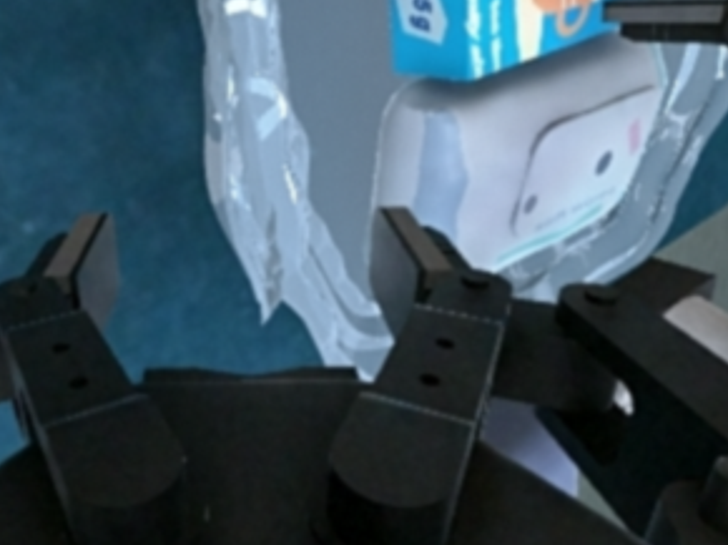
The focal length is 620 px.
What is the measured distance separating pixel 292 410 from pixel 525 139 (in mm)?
259

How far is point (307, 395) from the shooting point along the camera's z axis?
8.5 cm

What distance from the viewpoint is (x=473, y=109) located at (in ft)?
0.958

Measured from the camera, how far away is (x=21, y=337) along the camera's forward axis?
79 millimetres

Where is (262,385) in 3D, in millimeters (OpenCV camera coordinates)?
(-15, 16, 86)

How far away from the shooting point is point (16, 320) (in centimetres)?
9.1

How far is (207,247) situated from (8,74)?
0.122 meters

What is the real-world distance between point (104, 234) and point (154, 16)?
151 millimetres

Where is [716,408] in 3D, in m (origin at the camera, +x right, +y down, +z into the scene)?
(0.041, 0.017, 0.091)

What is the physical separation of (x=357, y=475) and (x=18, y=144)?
22.1 cm

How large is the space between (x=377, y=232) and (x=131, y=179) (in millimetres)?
154

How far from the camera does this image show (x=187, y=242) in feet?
0.953

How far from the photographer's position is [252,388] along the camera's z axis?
8.5cm

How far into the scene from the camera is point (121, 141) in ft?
0.824

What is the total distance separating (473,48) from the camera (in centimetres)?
28.9

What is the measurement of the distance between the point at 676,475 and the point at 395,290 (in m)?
0.060

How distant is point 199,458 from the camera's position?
0.235 ft

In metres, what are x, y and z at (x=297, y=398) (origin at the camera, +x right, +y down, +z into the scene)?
(-0.010, 0.017, 0.084)
